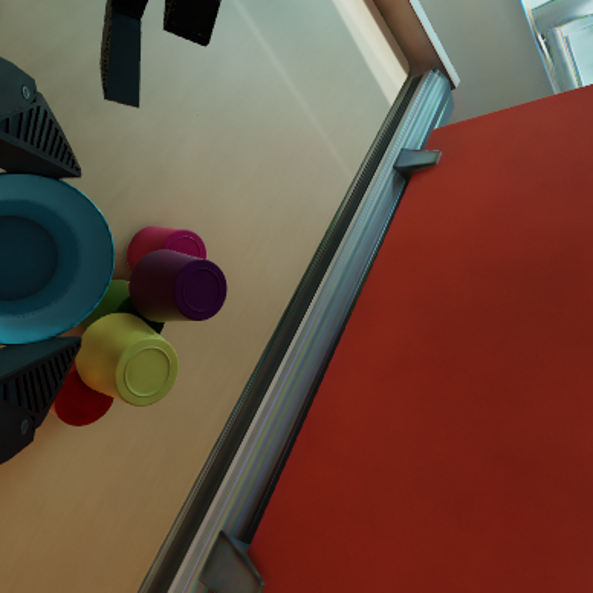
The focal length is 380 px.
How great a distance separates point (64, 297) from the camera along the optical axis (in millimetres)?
198

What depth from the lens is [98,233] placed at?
18.3 cm

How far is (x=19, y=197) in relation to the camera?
177 mm

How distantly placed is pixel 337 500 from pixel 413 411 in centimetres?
13.0

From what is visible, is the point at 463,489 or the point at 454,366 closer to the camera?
the point at 463,489

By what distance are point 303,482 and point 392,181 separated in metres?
0.51

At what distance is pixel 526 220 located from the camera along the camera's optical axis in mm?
529

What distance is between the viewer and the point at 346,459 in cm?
49.8

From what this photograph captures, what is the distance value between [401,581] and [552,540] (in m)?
0.13

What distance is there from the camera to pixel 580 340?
42.6 cm

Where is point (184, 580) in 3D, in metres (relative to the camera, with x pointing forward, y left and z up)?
(0.489, 0.138, -0.320)

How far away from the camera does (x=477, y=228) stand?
0.57 meters

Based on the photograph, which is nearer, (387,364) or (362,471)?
(362,471)

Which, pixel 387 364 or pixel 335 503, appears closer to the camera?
pixel 335 503

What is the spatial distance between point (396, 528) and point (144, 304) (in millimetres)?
327

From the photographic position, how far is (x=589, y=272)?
453 millimetres

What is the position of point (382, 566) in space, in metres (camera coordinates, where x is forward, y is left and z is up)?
(0.421, -0.073, -0.244)
